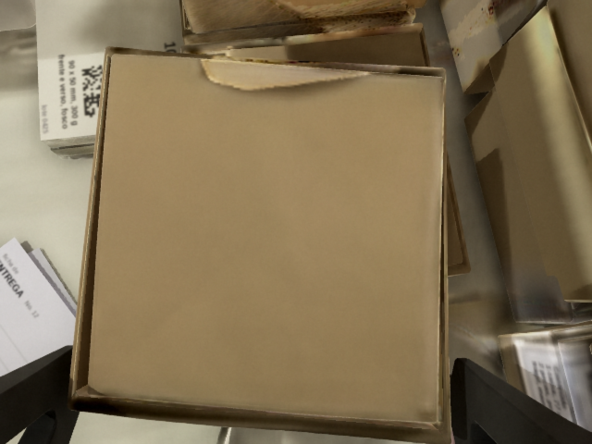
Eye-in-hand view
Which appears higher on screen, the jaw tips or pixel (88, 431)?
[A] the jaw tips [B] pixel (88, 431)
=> A
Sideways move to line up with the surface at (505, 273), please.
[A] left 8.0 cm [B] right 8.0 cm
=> B
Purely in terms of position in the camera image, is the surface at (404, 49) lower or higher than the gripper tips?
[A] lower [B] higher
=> B
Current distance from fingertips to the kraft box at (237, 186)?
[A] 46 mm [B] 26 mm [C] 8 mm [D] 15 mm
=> A
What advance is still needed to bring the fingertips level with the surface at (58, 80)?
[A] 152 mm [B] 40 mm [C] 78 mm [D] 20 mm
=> C
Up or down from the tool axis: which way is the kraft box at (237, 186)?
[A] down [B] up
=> B
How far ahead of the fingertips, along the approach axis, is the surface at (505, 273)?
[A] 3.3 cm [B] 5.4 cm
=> B
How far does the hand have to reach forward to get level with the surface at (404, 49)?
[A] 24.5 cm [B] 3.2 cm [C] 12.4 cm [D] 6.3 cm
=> D
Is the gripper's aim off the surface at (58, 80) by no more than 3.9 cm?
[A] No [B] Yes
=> A
